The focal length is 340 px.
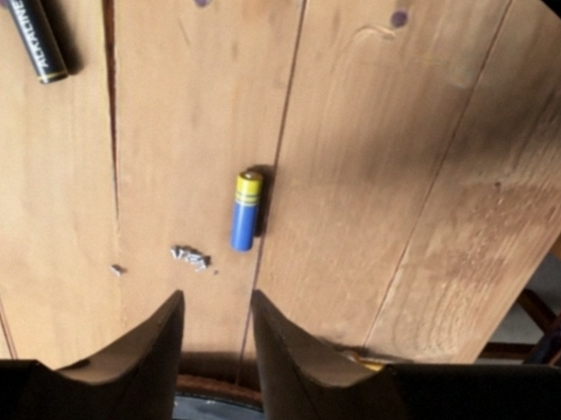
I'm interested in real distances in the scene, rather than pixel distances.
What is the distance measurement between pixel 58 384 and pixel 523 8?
231mm

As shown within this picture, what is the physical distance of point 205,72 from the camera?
0.549ft

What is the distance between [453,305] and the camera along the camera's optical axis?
0.940ft

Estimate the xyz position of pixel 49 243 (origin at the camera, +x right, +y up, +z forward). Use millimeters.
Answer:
(-157, -22, 200)

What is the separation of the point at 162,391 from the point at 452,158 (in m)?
0.195

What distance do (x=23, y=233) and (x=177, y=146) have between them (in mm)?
121

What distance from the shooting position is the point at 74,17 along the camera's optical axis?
0.464 feet

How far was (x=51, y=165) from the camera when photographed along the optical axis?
17.4cm

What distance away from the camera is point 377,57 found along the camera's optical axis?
0.182 meters

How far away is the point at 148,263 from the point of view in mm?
222

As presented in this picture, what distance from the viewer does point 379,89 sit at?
19.1cm

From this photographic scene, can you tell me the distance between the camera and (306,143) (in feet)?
0.651

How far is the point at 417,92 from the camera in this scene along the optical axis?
0.196 m

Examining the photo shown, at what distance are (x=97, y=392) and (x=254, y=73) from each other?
158 mm

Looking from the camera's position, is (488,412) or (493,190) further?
(493,190)

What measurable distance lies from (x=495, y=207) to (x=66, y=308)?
0.298 m

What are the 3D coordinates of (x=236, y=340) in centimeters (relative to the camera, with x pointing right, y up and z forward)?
(-4.2, -10.2, 27.4)

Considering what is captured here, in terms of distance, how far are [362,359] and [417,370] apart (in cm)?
29.1

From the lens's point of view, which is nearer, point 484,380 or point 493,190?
point 484,380

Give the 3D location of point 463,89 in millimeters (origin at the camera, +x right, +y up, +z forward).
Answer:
(88, 64, 200)
